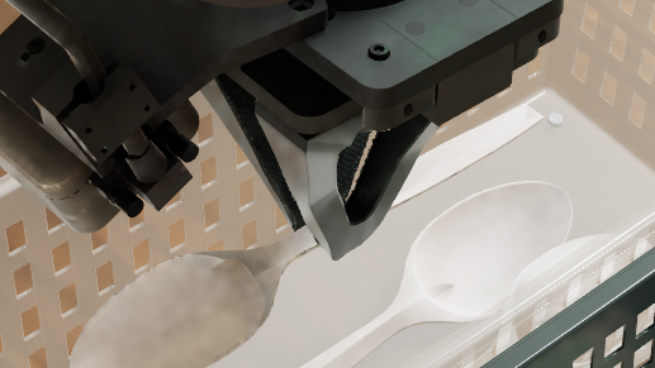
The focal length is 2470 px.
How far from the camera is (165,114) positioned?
57.3cm

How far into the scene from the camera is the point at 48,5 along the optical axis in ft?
1.731

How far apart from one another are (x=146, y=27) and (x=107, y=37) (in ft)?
0.033

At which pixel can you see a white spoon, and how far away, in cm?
(438, 269), 77.5 cm

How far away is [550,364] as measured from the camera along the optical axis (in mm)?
656

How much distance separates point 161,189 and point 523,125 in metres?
0.173

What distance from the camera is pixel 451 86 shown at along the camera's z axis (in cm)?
59.1

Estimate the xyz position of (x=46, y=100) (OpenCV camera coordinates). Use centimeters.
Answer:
(-6.3, -1.9, 55.1)

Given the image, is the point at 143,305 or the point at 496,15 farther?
the point at 143,305

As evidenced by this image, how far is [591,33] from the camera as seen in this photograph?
2.813 ft

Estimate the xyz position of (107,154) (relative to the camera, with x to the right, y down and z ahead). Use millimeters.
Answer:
(-49, -7, 555)

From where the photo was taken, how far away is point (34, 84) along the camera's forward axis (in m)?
0.586

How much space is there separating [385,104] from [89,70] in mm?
73

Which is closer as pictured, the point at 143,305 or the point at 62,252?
the point at 143,305

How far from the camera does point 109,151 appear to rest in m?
0.555

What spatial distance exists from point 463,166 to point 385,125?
0.122 meters

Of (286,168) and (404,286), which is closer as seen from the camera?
(286,168)

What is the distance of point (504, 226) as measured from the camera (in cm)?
78.1
